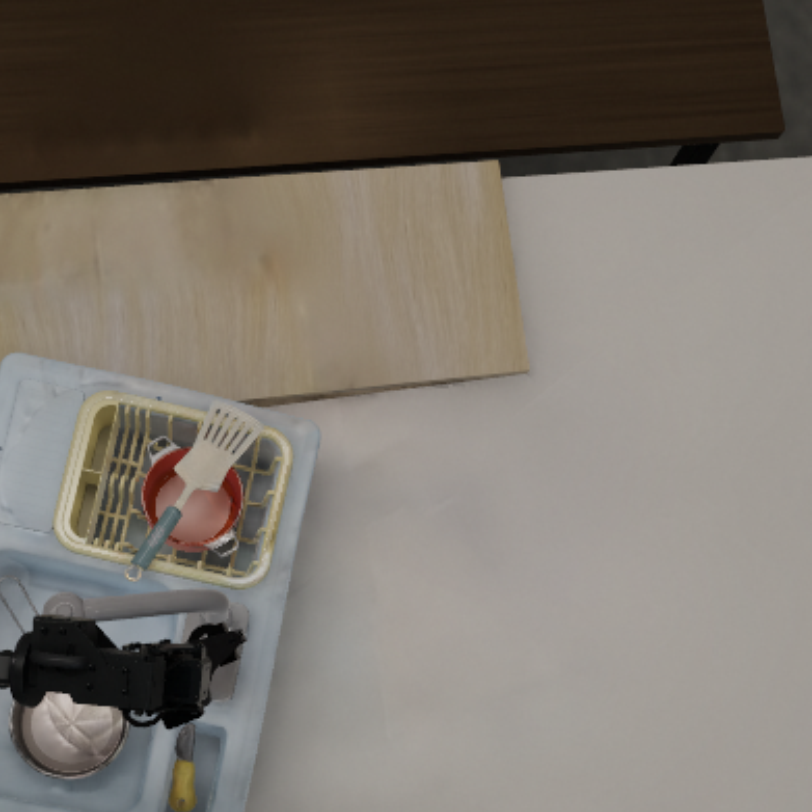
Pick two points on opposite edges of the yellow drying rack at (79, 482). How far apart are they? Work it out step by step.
Physical span: about 14.3 cm
Edges: (105, 560), (146, 399)
Span in pixels = sqrt((146 - 105)^2 + (560 - 399)^2) = 166 px
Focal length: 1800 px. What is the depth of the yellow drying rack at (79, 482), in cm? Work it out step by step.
Depth = focal length * physical span / span in pixels = 1800 * 14.3 / 166 = 155.1 cm
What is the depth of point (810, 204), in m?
1.780
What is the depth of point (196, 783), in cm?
153.7
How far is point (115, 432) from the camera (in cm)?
154.0
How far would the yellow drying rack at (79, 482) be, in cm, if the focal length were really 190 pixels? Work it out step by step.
Depth = focal length * physical span / span in pixels = 190 * 14.3 / 166 = 16.4 cm
